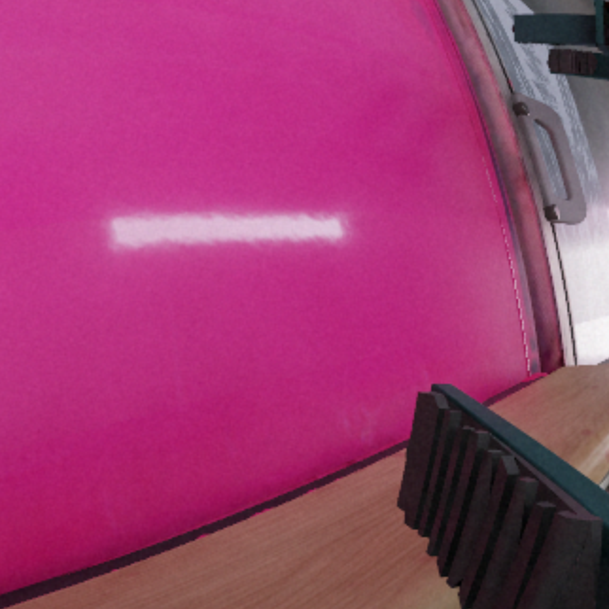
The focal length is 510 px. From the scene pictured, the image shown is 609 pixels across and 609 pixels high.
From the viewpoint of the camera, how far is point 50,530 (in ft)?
0.487

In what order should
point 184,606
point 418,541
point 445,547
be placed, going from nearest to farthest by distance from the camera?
point 445,547, point 184,606, point 418,541

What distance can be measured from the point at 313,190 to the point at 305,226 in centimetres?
2.2

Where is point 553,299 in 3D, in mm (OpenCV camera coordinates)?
(212, -12, 404)

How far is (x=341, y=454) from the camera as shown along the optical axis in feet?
0.800

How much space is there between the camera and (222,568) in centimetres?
12.9

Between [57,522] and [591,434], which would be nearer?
[57,522]

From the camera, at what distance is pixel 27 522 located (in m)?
0.144

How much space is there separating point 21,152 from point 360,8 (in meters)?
0.276

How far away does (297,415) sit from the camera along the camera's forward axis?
229 millimetres

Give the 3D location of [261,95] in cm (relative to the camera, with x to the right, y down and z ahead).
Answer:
(-1.8, -10.9, 25.2)

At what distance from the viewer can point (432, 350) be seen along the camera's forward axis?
0.306 metres

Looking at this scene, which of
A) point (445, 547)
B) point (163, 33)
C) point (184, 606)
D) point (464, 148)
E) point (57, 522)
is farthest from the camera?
point (464, 148)

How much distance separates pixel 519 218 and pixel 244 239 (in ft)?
0.957

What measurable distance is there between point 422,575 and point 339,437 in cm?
13.7

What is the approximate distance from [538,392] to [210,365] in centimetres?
21.2

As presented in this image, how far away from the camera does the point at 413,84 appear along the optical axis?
35.5 centimetres

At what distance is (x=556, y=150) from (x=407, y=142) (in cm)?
19.8

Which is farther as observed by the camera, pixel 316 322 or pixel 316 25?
pixel 316 25

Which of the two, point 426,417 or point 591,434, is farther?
point 591,434

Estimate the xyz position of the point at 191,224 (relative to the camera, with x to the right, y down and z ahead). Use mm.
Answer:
(-46, -35, 210)

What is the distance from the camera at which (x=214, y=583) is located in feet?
0.391

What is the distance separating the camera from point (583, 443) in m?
0.184
